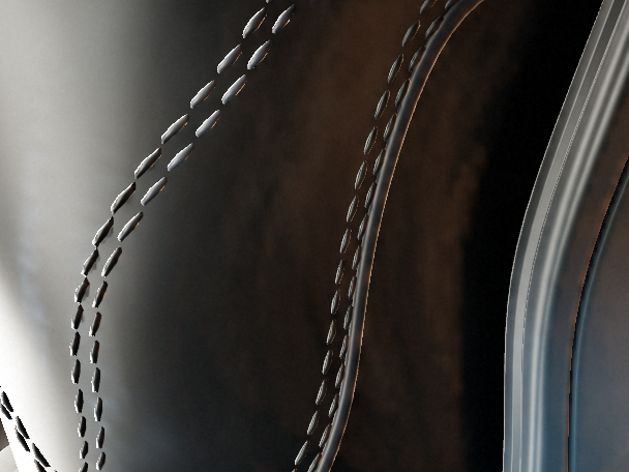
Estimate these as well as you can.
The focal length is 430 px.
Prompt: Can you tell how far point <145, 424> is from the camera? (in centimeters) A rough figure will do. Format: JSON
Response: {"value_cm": 4}

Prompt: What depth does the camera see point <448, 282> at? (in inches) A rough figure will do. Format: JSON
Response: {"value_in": 2}

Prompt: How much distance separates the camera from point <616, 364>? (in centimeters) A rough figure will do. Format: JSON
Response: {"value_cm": 5}

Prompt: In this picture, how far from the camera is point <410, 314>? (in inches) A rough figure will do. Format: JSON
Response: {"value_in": 2}

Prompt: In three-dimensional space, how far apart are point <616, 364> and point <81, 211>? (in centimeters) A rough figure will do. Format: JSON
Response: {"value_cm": 6}

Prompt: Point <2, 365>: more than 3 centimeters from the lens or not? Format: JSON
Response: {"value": true}

